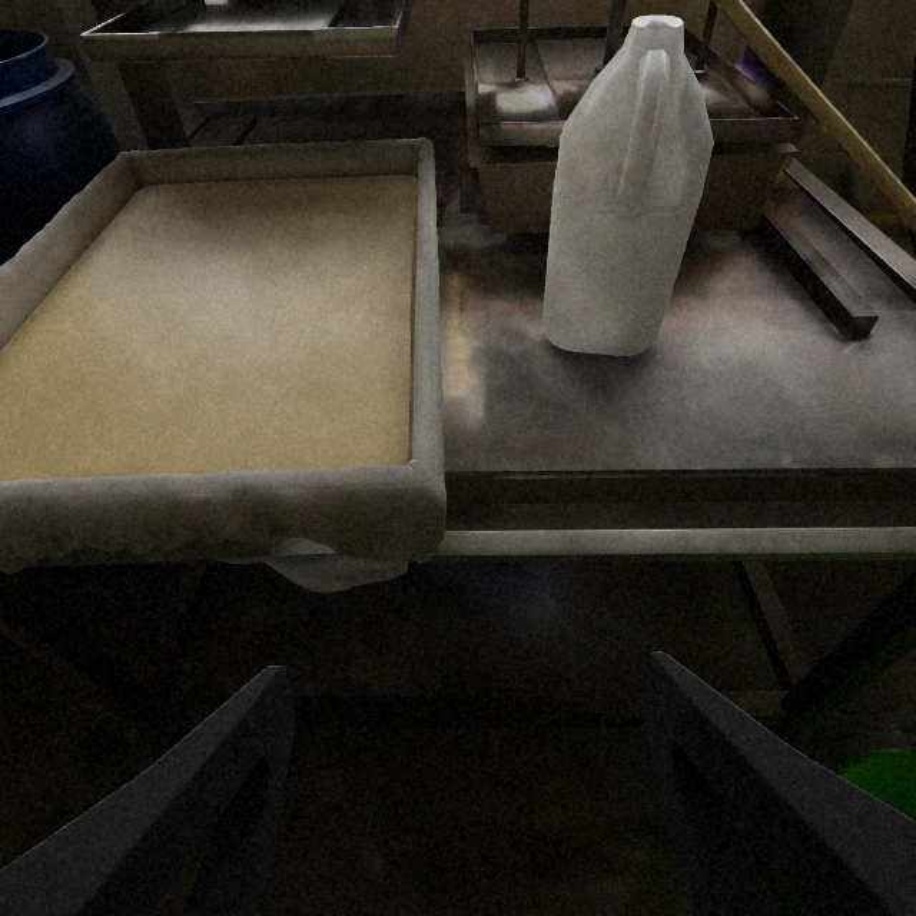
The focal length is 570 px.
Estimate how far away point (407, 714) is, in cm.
89.2
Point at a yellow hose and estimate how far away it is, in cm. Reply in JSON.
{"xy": [753, 29], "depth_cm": 60.3}
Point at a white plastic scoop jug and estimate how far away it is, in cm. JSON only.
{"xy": [630, 150], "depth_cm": 38.4}
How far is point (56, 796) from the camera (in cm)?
102.0
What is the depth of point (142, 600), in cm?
128.4
